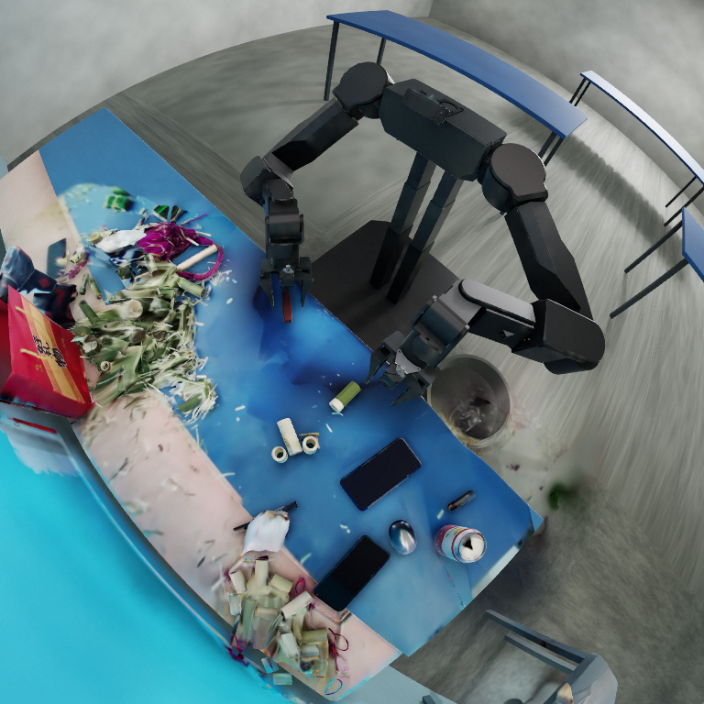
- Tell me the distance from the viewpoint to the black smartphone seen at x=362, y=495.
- about 637 mm
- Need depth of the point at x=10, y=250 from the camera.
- about 482 mm
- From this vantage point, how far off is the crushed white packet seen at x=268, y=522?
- about 578 mm
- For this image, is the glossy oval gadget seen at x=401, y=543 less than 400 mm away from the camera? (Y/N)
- N
